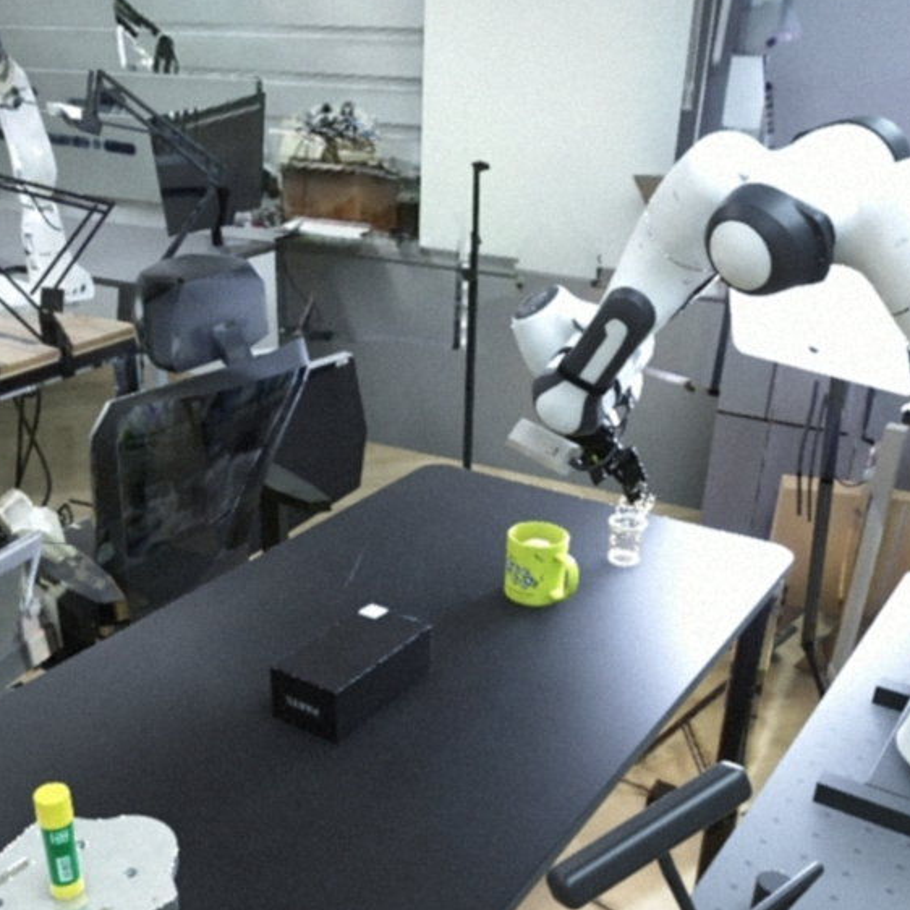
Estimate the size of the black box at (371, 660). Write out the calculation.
Actual size ≈ 22.3 cm
Endpoints: (280, 719), (428, 625)
Apparent size = sqrt((428 - 280)^2 + (719 - 625)^2) = 175 px
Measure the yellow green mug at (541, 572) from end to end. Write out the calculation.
Actual size ≈ 12.4 cm
Endpoints: (541, 523), (541, 605)
Apparent size = 605 - 523 = 82 px
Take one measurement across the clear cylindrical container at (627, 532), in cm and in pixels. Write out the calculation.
Actual size ≈ 8.3 cm
Endpoints: (627, 513), (627, 565)
Apparent size = 565 - 513 = 52 px
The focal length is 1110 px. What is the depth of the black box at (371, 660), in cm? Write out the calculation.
Depth = focal length * actual size / apparent size = 1110 * 22.3 / 175 = 141.4 cm
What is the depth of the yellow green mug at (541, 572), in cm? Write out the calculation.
Depth = focal length * actual size / apparent size = 1110 * 12.4 / 82 = 167.9 cm
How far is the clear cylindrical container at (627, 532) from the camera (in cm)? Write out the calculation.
Depth = focal length * actual size / apparent size = 1110 * 8.3 / 52 = 177.2 cm
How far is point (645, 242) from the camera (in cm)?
117.4
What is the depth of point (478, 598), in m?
1.616
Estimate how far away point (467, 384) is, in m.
3.029
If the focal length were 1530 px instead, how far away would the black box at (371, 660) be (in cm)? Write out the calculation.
Depth = focal length * actual size / apparent size = 1530 * 22.3 / 175 = 195.0 cm
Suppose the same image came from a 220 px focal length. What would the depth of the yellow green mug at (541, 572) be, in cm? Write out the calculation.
Depth = focal length * actual size / apparent size = 220 * 12.4 / 82 = 33.3 cm
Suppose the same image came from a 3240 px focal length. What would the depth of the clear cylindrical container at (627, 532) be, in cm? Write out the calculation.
Depth = focal length * actual size / apparent size = 3240 * 8.3 / 52 = 517.2 cm
